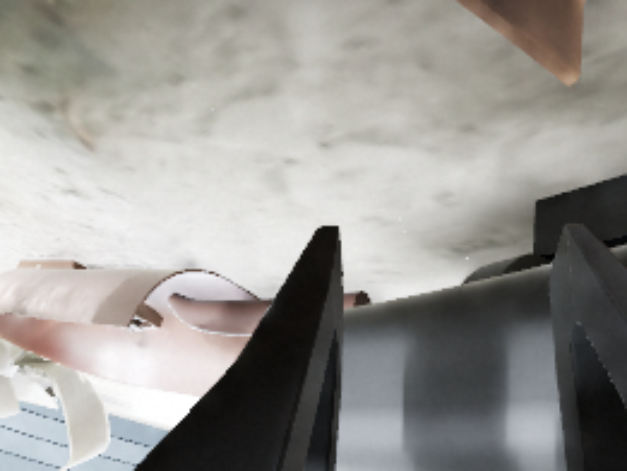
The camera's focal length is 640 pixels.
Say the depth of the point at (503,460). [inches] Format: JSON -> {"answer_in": 6.1}
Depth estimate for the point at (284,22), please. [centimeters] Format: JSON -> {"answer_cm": 17.9}
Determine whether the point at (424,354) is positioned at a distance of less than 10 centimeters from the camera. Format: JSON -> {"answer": false}
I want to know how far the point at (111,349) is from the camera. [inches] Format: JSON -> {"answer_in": 24.5}
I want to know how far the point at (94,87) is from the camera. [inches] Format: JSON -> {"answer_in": 9.2}
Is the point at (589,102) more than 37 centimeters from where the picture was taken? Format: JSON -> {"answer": false}
